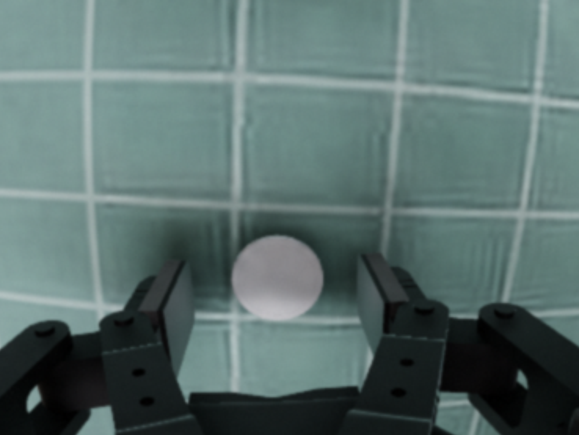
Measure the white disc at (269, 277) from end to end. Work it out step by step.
Actual size ≈ 2.8 cm
Endpoints: (232, 277), (322, 277)
Size in pixels = 322 - 232 = 90 px
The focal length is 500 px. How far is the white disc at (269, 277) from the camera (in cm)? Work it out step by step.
Distance = focal length × actual size / size in pixels = 500 × 2.8 / 90 = 15.6 cm
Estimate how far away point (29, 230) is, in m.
0.149
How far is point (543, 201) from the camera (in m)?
0.160
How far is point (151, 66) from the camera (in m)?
0.141
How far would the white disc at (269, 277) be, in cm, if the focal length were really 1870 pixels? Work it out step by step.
Distance = focal length × actual size / size in pixels = 1870 × 2.8 / 90 = 58.2 cm
